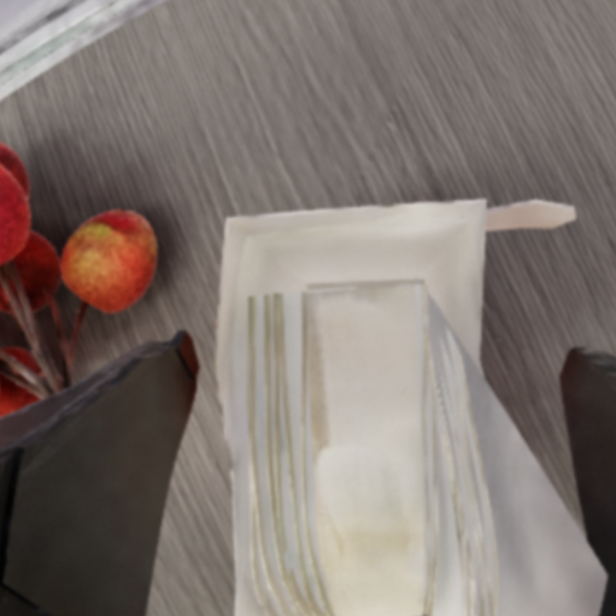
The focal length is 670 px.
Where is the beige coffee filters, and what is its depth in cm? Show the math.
Location: (337, 470)
Edge pixels: (250, 488), (486, 482)
Span in the image = √((486 - 250)² + (488 - 482)²) = 236 px
True span ≈ 5.9 cm
Depth = focal length · true span / span in the image = 670 · 5.9 / 236 = 16.8 cm
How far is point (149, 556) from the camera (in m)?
0.125
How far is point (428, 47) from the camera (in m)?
0.268
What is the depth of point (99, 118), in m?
0.279
